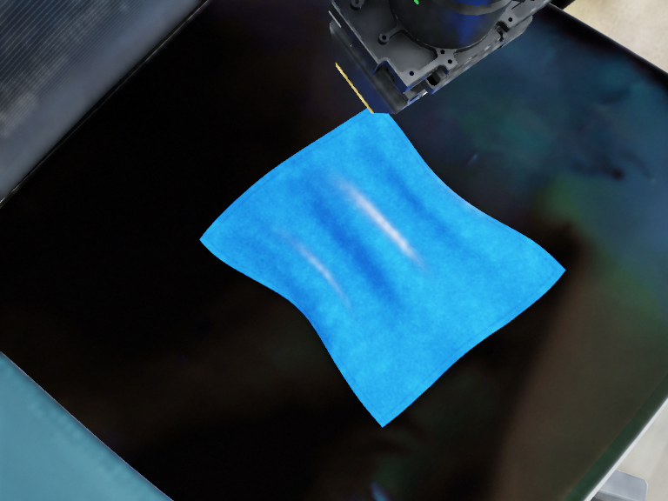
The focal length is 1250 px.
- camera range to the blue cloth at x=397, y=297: 34.0 in
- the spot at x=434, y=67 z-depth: 24.6 in
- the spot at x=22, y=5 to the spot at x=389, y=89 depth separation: 4.5 in
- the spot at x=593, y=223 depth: 34.8 in
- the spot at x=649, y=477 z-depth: 54.4 in
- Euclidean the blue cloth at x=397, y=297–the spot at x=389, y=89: 9.4 in
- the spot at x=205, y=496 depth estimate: 31.7 in
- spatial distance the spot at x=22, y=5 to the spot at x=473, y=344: 14.4 in
